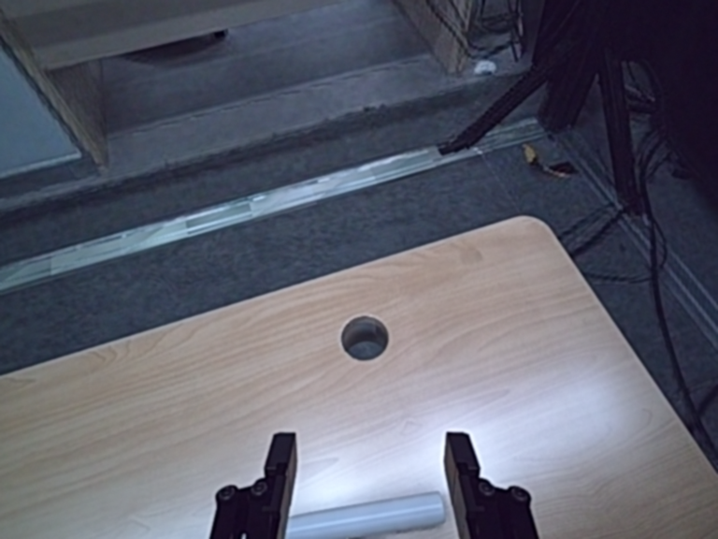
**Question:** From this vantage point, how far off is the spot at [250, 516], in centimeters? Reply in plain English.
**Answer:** The spot at [250, 516] sits 14.0 centimeters from the camera.

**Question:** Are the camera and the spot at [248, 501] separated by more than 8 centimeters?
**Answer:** yes

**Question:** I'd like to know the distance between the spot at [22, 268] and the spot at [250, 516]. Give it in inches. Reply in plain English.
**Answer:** distance from the spot at [22, 268] to the spot at [250, 516] is roughly 55.4 inches

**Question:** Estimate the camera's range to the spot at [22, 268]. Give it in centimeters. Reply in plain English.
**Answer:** The z-distance from the camera to the spot at [22, 268] is 125.3 centimeters.

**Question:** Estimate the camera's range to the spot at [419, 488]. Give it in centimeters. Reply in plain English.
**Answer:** The spot at [419, 488] lies at roughly 41.2 centimeters from the camera.

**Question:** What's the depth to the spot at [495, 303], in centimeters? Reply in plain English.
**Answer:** The depth of the spot at [495, 303] is 50.1 centimeters.

